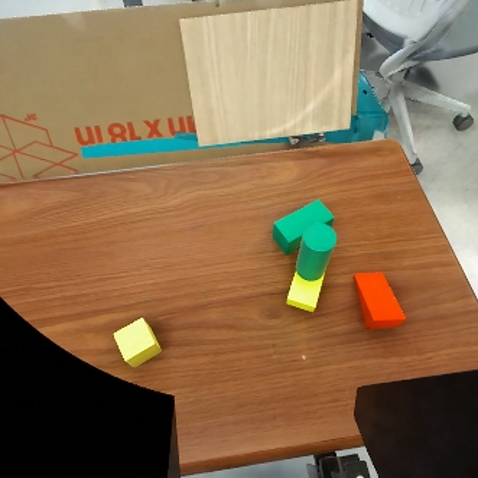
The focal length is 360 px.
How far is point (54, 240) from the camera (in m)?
0.407
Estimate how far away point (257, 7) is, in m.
0.428
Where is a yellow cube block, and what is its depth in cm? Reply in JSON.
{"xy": [132, 344], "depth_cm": 31.8}
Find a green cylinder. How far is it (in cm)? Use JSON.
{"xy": [311, 247], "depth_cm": 31.0}
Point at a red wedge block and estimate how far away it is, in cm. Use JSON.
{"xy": [376, 312], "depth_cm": 33.6}
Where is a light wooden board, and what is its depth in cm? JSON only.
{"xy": [288, 96], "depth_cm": 48.0}
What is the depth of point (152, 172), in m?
0.454
